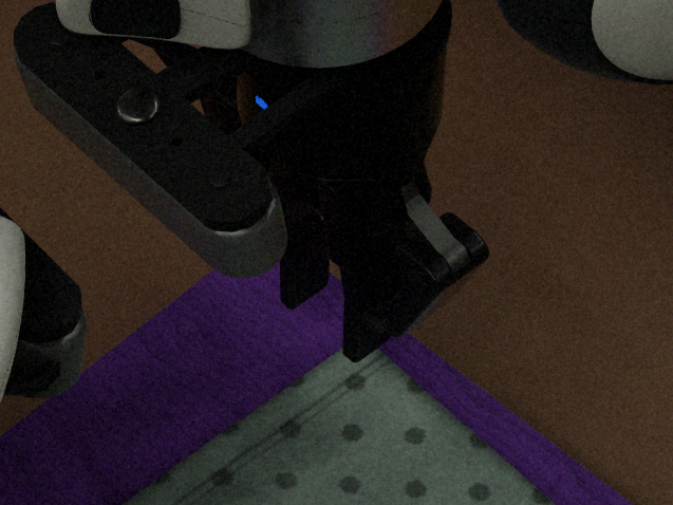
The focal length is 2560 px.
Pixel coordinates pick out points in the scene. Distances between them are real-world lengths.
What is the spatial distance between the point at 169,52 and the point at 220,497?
0.696 ft

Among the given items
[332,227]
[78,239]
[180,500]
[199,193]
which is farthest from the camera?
[78,239]

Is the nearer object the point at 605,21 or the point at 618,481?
the point at 605,21

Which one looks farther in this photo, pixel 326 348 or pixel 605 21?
pixel 326 348

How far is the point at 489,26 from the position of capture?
51.23 inches

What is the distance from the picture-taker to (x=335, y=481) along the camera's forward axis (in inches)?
40.56

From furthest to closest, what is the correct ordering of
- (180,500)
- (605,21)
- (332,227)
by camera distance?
(180,500), (332,227), (605,21)

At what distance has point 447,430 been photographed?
1047mm

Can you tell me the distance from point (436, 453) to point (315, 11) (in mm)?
275

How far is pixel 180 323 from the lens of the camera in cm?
108.4

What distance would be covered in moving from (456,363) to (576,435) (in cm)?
6.5

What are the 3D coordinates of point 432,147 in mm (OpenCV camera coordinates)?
(47, -51, 1250)

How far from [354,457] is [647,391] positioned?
183 millimetres

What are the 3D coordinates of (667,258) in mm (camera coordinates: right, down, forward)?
(156, 3, 1209)

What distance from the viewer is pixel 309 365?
1.072 metres

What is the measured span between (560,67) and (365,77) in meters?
0.425

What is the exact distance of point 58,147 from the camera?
1246 millimetres

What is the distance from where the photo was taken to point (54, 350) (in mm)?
798

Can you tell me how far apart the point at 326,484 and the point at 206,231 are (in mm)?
230

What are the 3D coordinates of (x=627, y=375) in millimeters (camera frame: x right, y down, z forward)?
(132, 56, 1165)

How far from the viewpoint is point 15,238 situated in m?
0.779

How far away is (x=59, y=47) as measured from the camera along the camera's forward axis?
0.863 metres
